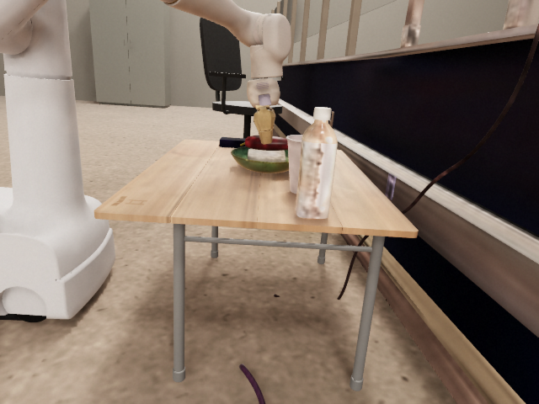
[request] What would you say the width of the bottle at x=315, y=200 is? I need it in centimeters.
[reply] 6.3 cm.
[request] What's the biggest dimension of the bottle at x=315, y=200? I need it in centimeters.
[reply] 18.4 cm.
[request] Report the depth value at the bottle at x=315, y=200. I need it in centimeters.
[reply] 70.5 cm.
